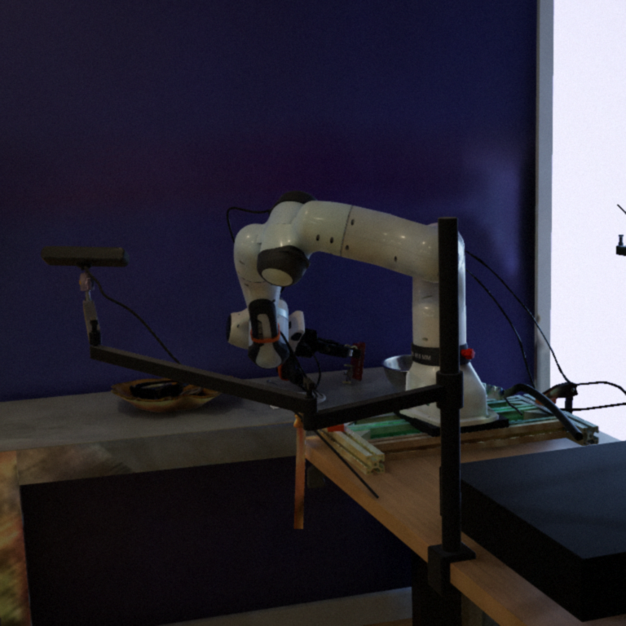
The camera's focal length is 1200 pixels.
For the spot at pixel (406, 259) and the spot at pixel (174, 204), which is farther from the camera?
the spot at pixel (174, 204)
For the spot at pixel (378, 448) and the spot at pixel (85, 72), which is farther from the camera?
the spot at pixel (85, 72)
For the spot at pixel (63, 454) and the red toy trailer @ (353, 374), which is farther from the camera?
the red toy trailer @ (353, 374)
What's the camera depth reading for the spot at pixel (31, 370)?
about 304 centimetres
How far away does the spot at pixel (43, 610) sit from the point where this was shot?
about 316 centimetres
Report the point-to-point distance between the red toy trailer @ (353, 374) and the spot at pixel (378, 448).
about 75 centimetres
